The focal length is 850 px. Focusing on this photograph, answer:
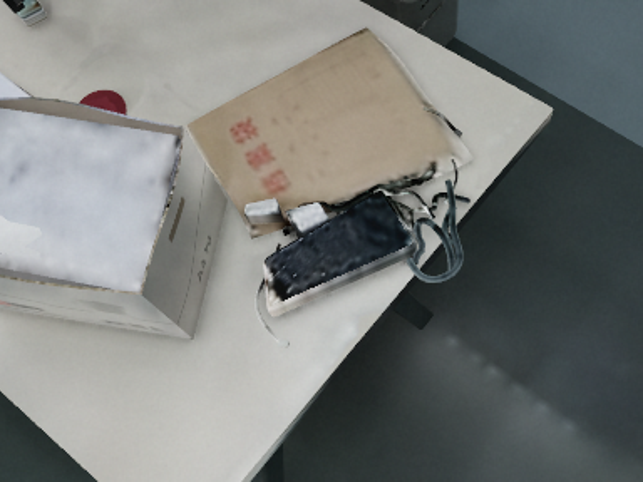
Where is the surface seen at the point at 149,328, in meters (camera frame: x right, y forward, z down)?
(-0.248, 1.224, 0.127)

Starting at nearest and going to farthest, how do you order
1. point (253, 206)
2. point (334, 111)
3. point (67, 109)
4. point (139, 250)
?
point (139, 250)
point (67, 109)
point (253, 206)
point (334, 111)

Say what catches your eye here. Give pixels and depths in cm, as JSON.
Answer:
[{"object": "white adapter", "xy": [310, 213], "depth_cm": 126.4}, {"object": "brown paper envelope", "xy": [335, 112], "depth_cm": 135.2}, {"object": "black power adapter", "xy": [345, 240], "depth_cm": 122.9}, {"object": "white cardboard box", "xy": [180, 278], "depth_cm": 115.7}]

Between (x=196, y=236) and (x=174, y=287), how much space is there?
0.089m

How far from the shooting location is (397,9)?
194.9 cm

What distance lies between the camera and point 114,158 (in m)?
1.127

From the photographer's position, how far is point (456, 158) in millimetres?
1297

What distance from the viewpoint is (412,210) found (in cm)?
126.7

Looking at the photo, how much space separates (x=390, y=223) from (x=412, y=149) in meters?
0.146

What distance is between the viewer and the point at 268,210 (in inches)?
49.79

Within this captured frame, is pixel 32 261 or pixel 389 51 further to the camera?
pixel 389 51

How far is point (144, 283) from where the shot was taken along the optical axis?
1045 millimetres

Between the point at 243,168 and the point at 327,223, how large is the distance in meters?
0.182

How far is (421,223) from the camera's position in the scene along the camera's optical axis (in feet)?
4.078

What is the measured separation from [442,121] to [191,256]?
446 millimetres

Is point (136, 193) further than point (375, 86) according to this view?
No

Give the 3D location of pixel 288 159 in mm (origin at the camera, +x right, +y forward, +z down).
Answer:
(-51, 1330, -127)

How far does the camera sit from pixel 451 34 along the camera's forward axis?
7.216 feet
